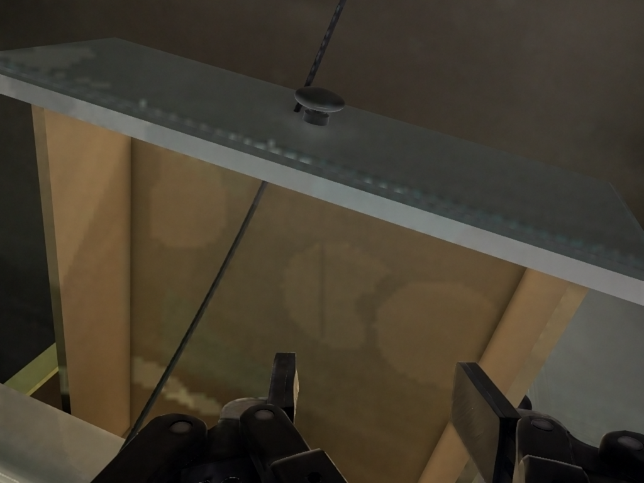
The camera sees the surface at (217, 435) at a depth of five inches.
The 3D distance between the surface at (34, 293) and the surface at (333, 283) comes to sixty-seven inches.
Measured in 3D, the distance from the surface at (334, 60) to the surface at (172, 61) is thirty inches.
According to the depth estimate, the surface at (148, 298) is twenty inches from the camera.
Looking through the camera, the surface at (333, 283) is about seventeen inches away.
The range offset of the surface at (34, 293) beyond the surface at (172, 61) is fifty-five inches.
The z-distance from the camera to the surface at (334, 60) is forty-two inches.
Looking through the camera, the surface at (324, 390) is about nineteen inches away.
